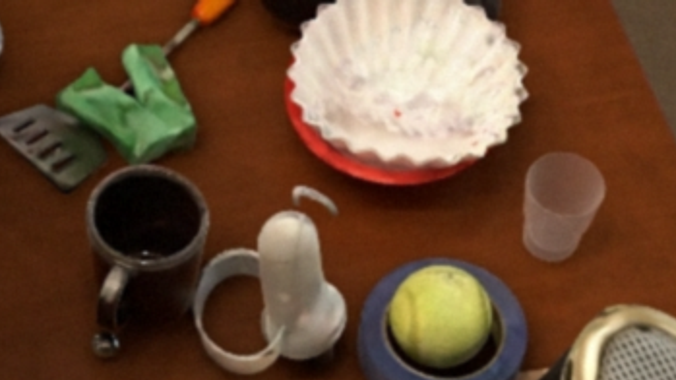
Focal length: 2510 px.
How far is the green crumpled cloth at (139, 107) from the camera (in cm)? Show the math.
Actual size ≈ 6.4 cm
Endpoints: (96, 131), (180, 86)
Apparent size = √((180 - 96)² + (131 - 86)²) = 95 px
Distance from the camera = focal length · actual size / apparent size = 2510 · 6.4 / 95 = 169.1 cm
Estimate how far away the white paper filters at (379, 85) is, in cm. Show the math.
Actual size ≈ 14.9 cm
Endpoints: (296, 85), (522, 85)
Apparent size = 522 - 296 = 226 px
Distance from the camera = focal length · actual size / apparent size = 2510 · 14.9 / 226 = 165.5 cm
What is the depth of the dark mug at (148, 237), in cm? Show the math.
Actual size ≈ 10.8 cm
Endpoints: (142, 165), (157, 329)
Apparent size = √((157 - 142)² + (329 - 165)²) = 165 px
Distance from the camera = focal length · actual size / apparent size = 2510 · 10.8 / 165 = 164.3 cm
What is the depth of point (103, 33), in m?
1.732
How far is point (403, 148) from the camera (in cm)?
168.6
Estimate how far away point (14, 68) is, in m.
1.712
